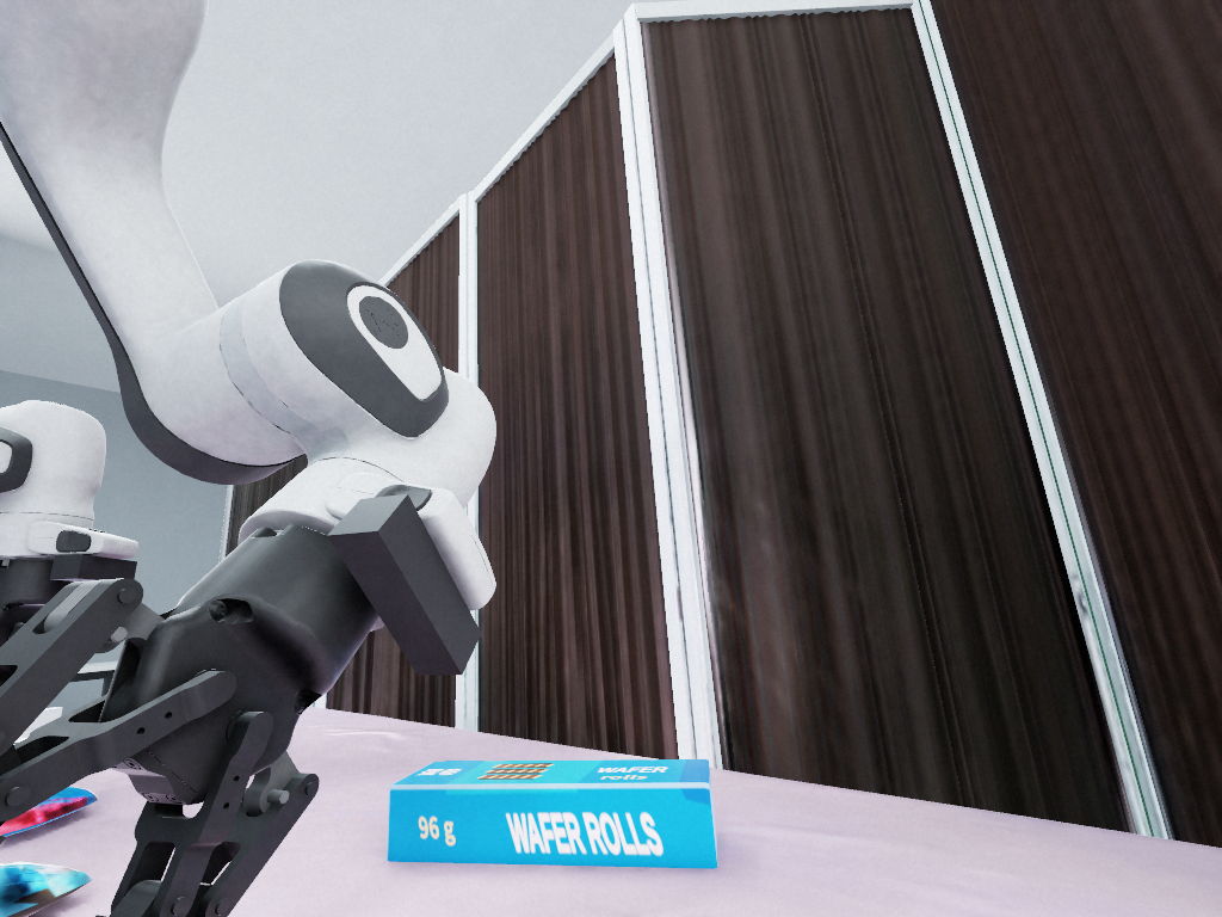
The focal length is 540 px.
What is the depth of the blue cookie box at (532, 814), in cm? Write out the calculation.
Actual size ≈ 20.6 cm
Edge pixels: (388, 814), (714, 814)
Size in the image = 714 - 388 = 326 px
Depth = focal length · actual size / size in the image = 540 · 20.6 / 326 = 34.1 cm
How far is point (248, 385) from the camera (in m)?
0.286
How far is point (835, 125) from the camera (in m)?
0.762
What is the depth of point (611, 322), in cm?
77.6
